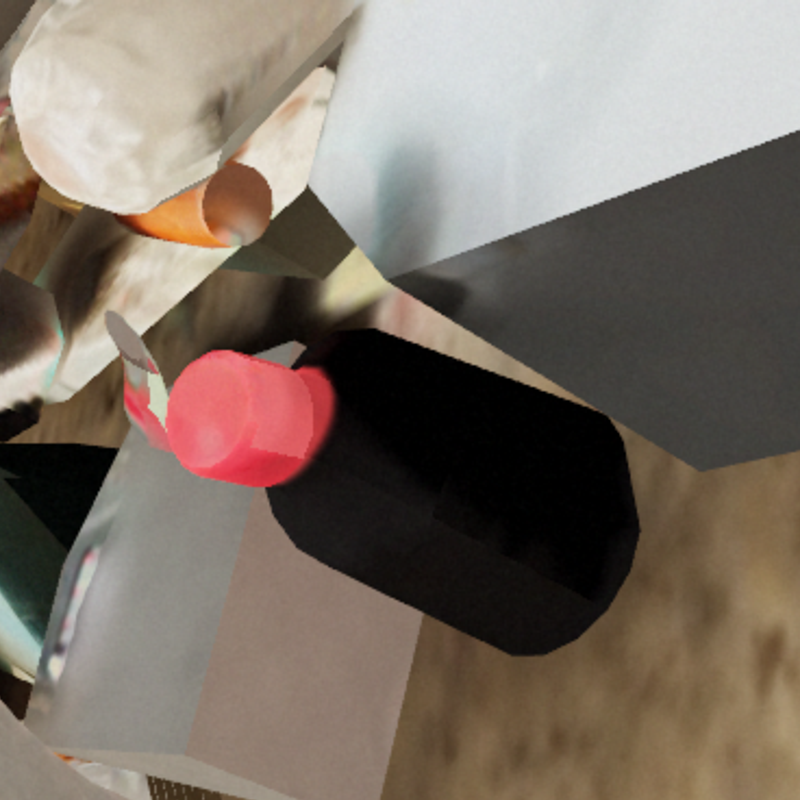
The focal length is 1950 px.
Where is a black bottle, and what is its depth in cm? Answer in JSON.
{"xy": [518, 514], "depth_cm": 64.2}
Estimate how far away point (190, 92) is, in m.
0.628
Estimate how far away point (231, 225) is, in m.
0.707
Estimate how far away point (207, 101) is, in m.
0.632
